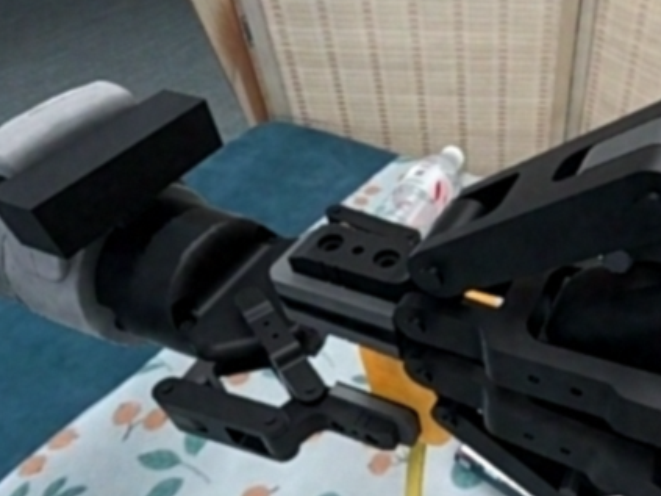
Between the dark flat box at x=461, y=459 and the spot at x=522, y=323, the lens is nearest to the spot at x=522, y=323.
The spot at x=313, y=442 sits 52.3 cm from the camera.
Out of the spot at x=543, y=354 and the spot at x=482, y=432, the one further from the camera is the spot at x=482, y=432.
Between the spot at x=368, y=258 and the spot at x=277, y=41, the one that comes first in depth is the spot at x=368, y=258.
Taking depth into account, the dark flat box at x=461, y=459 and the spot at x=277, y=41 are 69.4 cm apart.
